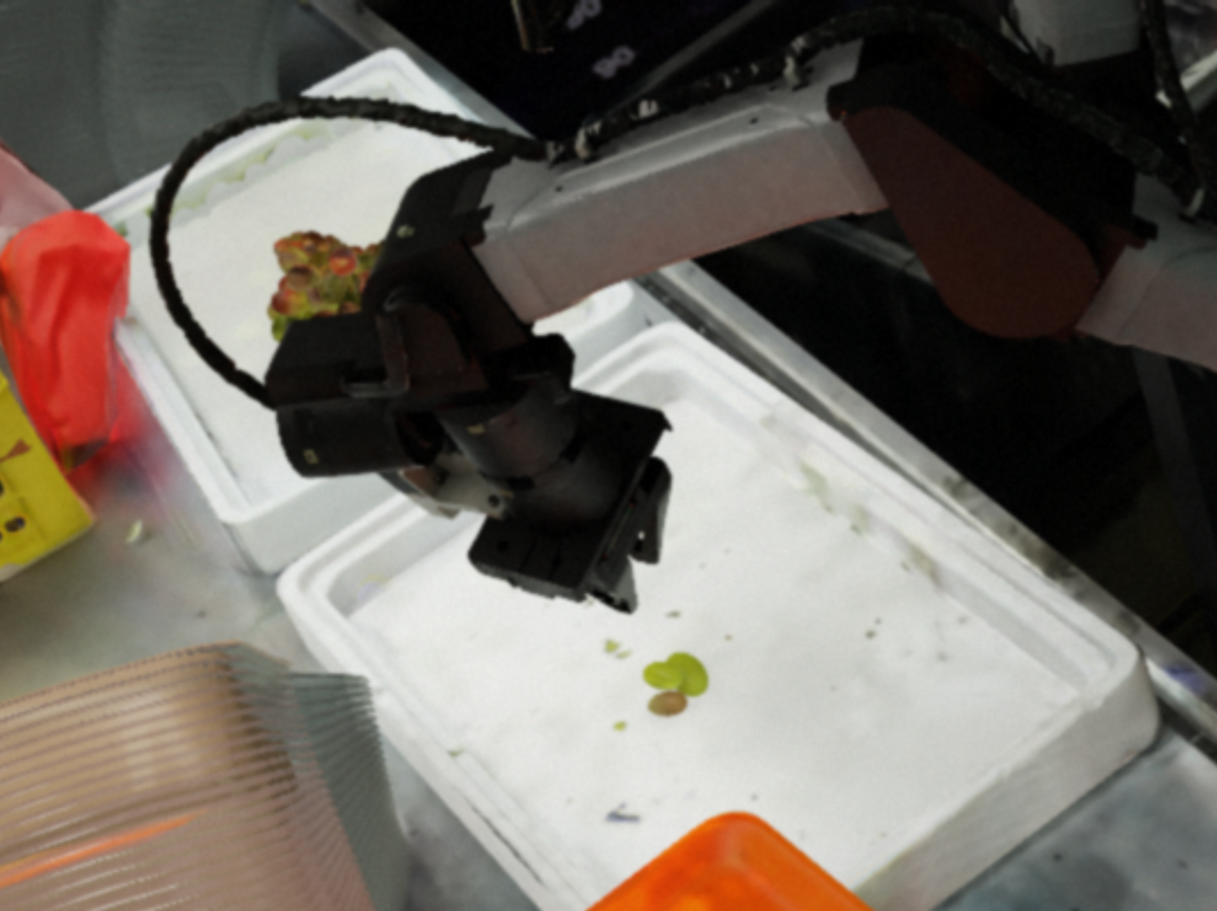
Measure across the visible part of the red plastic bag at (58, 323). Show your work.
True size: about 17.2 cm
Endpoints: (58, 212), (58, 463)
Apparent size = 463 - 212 = 251 px
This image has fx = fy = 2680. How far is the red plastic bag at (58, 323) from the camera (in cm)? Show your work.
Distance = focal length * true size / apparent size = 2680 * 17.2 / 251 = 183.6 cm
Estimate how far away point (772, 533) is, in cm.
152.8
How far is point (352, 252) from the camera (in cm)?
175.0
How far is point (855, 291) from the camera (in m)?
1.772
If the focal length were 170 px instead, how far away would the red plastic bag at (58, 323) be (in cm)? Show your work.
Distance = focal length * true size / apparent size = 170 * 17.2 / 251 = 11.6 cm
